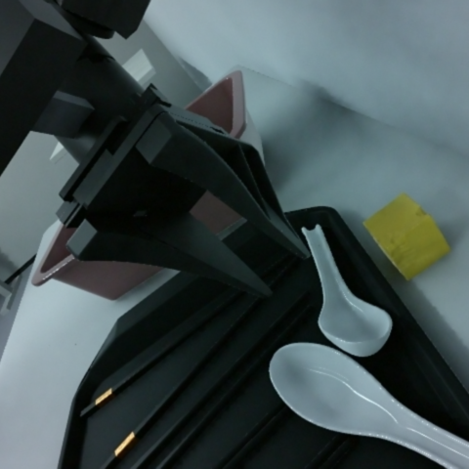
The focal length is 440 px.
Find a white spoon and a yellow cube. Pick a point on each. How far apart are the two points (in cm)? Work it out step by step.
White spoon: at (354, 323), depth ≈ 28.1 cm
Yellow cube: at (405, 242), depth ≈ 27.1 cm
Gap across the image ≈ 5.9 cm
Depth gap = 28.1 - 27.1 = 1.0 cm
Straight-line distance = sqrt(gap across the image^2 + depth gap^2) = sqrt(5.9^2 + 1.0^2) = 6.0 cm
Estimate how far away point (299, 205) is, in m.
0.43
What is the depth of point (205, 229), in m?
0.29
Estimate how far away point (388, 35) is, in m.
0.30
